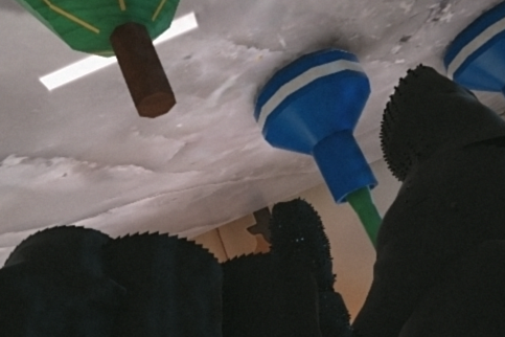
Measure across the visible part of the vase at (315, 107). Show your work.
True size ≈ 9.7 cm
Opposite edges: (292, 61), (356, 189)
Size in pixels = √((356 - 292)² + (189 - 61)²) = 143 px
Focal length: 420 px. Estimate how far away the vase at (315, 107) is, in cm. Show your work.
Distance from the camera = focal length × true size / size in pixels = 420 × 9.7 / 143 = 28.5 cm
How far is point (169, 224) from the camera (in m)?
0.512
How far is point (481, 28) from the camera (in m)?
0.327
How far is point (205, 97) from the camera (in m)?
0.287
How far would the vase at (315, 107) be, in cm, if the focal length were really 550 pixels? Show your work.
Distance from the camera = focal length × true size / size in pixels = 550 × 9.7 / 143 = 37.3 cm
